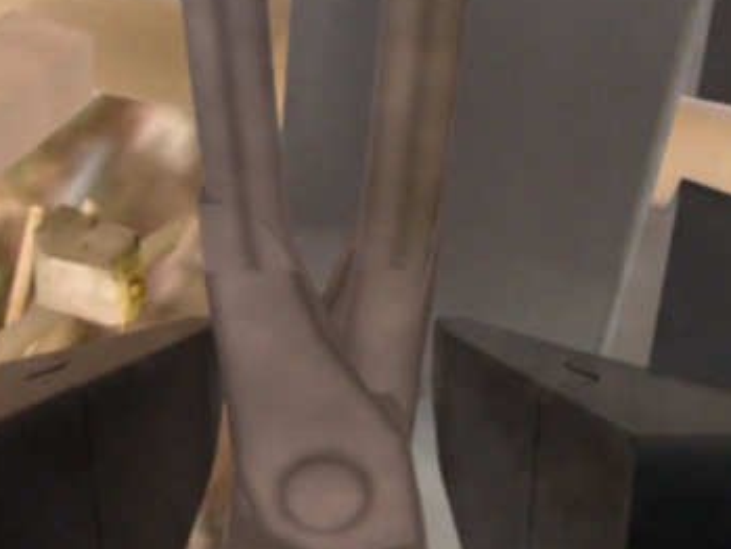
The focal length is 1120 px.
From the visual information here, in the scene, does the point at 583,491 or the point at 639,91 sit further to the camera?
the point at 639,91

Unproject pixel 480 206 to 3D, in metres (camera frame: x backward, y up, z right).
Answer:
(-0.272, 0.016, 0.028)

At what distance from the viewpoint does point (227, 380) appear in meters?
0.132

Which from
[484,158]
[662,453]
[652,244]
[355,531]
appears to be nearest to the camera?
[662,453]

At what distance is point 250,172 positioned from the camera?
0.400 ft

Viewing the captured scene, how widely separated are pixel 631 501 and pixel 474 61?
19.2cm

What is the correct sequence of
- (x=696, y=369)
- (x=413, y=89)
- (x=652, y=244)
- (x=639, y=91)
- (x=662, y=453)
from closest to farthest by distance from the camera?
(x=662, y=453), (x=413, y=89), (x=639, y=91), (x=696, y=369), (x=652, y=244)

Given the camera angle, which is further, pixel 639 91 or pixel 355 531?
pixel 639 91

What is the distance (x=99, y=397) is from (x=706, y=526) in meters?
0.049

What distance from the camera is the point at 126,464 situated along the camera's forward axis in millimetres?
101

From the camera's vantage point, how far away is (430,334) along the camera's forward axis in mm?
297

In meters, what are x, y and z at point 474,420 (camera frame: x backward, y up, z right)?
(-0.113, -0.015, 0.011)

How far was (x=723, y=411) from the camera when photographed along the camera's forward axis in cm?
7.9

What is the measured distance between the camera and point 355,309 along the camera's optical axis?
0.430ft

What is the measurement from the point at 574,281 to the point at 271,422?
15.4 centimetres

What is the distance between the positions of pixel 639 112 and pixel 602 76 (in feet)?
0.038

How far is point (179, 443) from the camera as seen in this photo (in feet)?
0.387

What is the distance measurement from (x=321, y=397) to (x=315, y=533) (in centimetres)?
2.0

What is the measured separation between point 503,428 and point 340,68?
0.174m

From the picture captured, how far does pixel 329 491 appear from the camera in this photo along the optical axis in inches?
5.40

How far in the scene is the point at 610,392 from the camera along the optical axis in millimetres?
86

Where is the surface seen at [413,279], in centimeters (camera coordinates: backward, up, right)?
(-12.8, -0.1, 0.5)

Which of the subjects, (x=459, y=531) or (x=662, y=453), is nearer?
(x=662, y=453)
